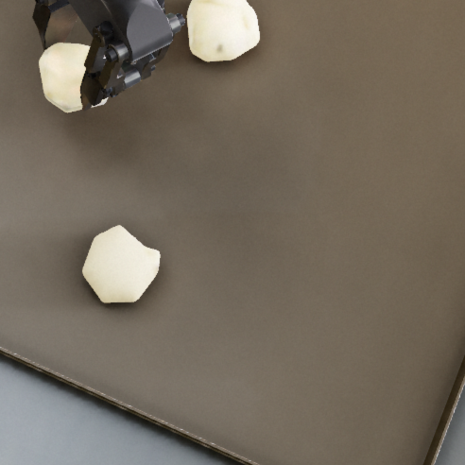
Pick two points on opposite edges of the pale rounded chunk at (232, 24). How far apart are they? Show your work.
Actual span ≈ 3.9 cm
Endpoints: (188, 28), (257, 22)
Span in the image = √((257 - 188)² + (28 - 22)²) = 69 px
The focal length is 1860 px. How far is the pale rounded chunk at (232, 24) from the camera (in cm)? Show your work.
Depth = focal length × actual span / span in the image = 1860 × 3.9 / 69 = 105.1 cm
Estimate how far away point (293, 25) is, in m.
1.067
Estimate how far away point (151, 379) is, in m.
0.992
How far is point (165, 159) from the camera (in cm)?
103.7
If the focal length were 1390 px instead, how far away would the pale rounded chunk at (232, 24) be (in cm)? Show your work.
Depth = focal length × actual span / span in the image = 1390 × 3.9 / 69 = 78.6 cm
